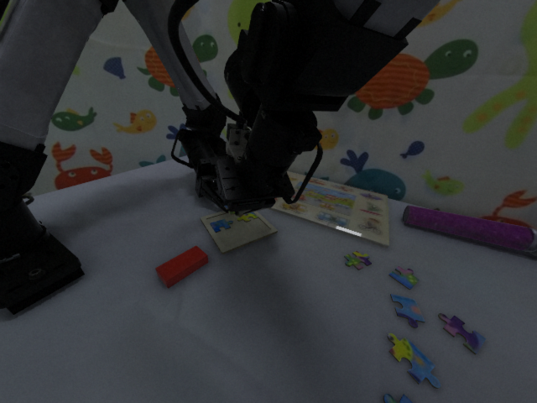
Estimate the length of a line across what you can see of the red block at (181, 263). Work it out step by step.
Physical span: about 3.2 cm
Edges: (176, 256), (189, 275)
Apparent span = sqrt((189 - 176)^2 + (275 - 256)^2) = 23 px
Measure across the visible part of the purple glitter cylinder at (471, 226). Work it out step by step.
Physical span: about 3.9 cm
Edges: (469, 238), (474, 217)
Apparent span = sqrt((474 - 469)^2 + (238 - 217)^2) = 22 px
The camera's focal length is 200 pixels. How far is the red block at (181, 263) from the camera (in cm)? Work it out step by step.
Depth = focal length * physical span / apparent span = 200 * 3.2 / 23 = 27.8 cm
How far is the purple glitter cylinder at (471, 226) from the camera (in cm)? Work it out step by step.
Depth = focal length * physical span / apparent span = 200 * 3.9 / 22 = 35.5 cm
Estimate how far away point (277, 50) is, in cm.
11.4
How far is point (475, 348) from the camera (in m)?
0.21
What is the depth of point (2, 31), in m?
0.20
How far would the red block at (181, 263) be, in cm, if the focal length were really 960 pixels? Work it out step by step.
Depth = focal length * physical span / apparent span = 960 * 3.2 / 23 = 133.6 cm
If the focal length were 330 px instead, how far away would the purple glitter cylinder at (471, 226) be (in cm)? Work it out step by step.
Depth = focal length * physical span / apparent span = 330 * 3.9 / 22 = 58.5 cm
